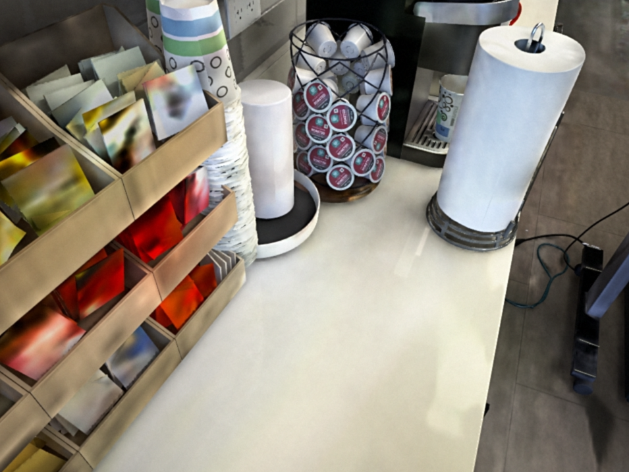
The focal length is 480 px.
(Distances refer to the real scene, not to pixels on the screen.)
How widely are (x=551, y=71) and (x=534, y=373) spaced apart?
130.1 cm

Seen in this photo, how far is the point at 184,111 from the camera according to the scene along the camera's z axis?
53.5cm

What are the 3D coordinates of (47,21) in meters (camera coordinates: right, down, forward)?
(-0.307, -0.246, 0.569)

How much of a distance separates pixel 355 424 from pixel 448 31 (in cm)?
64.3

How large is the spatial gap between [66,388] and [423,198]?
679 mm

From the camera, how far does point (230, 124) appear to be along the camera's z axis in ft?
1.958

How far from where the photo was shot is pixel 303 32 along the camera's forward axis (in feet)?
3.980

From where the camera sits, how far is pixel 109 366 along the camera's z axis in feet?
1.947

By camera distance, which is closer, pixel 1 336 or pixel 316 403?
pixel 1 336

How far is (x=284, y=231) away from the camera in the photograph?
83.3cm

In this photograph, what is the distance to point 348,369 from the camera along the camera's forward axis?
0.667 metres

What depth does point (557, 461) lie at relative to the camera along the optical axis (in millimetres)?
1424

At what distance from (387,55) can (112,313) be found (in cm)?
58.3

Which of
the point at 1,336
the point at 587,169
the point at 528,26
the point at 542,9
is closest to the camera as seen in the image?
the point at 1,336

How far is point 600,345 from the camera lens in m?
1.718

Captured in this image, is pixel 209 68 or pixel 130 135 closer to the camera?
pixel 130 135

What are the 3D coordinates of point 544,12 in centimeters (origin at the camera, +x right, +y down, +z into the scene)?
(79.9, -77.6, 166.4)
